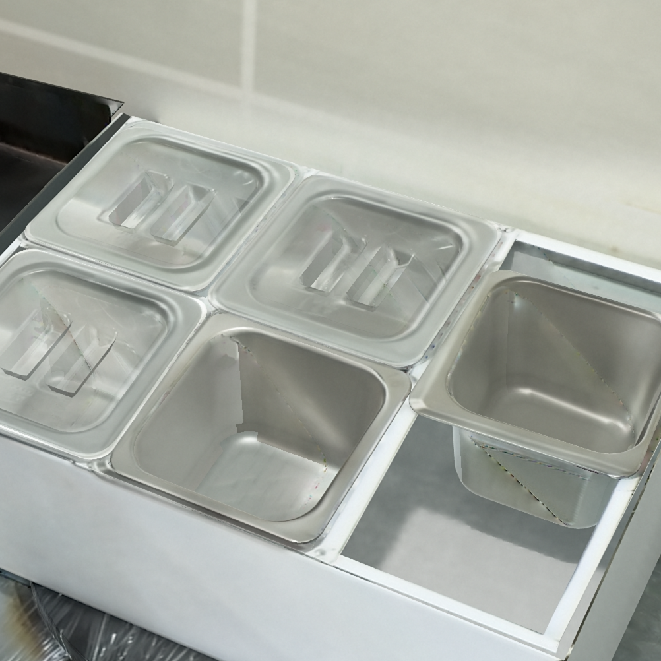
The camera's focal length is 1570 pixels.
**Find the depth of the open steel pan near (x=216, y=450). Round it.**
117 centimetres

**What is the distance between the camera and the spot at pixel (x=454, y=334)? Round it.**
113 centimetres

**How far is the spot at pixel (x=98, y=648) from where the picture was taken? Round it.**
108 centimetres

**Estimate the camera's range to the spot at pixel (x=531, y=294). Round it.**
118 centimetres

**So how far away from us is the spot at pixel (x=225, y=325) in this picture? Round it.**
114 centimetres

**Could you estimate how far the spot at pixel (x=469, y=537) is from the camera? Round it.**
120 centimetres

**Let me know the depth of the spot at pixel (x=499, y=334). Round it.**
120 centimetres

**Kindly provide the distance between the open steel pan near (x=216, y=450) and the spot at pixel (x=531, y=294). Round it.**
26 centimetres

